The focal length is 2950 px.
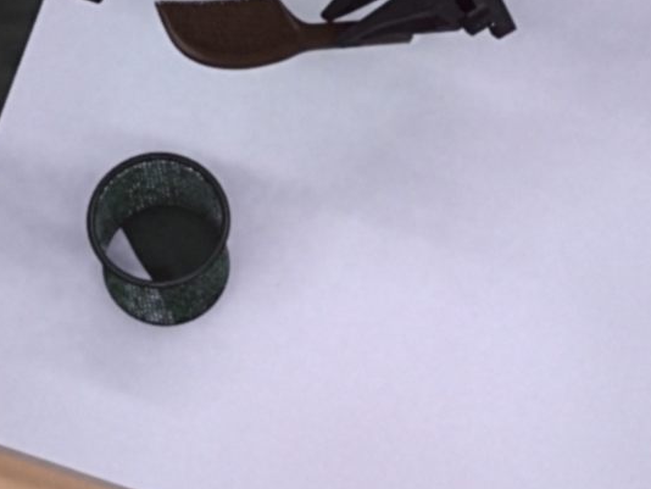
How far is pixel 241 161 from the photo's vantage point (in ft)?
6.447

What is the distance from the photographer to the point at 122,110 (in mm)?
1975

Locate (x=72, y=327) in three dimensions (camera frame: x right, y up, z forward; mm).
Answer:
(-165, -54, 1926)

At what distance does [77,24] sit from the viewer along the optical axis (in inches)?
78.46

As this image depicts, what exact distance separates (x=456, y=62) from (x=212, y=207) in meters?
0.207

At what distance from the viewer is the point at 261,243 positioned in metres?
1.948

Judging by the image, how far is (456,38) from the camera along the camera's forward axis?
1.995 metres

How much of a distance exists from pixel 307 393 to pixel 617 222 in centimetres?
23.7

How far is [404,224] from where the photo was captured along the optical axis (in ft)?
6.410

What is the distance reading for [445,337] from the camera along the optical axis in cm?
193.0

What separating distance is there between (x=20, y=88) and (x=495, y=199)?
32.7 cm

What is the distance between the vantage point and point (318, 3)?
6.565 feet

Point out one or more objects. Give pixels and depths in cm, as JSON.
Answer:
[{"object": "brown comb", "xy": [240, 31], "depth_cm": 180.3}, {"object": "black mesh cup", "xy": [196, 242], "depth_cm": 194.6}]

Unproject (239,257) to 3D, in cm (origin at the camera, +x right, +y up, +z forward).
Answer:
(-5.7, -0.9, 194.4)

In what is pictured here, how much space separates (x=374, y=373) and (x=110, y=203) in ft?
0.674
